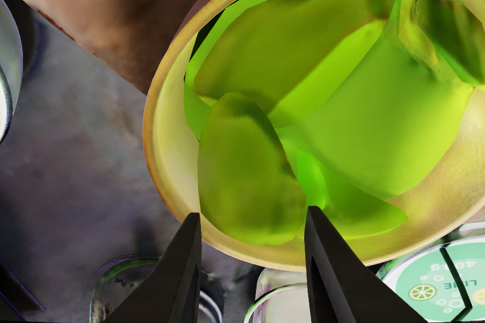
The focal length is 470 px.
How far must the jaws travel forward to reach the level of the thin dark green strip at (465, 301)? [cm]
3.9
Lateral offset direction of the thin dark green strip relative to the TCP: left or right?
right
Is the point at (118, 5) at a distance of less than 15 cm from the tips of the gripper fingers? Reply YES or NO.
YES
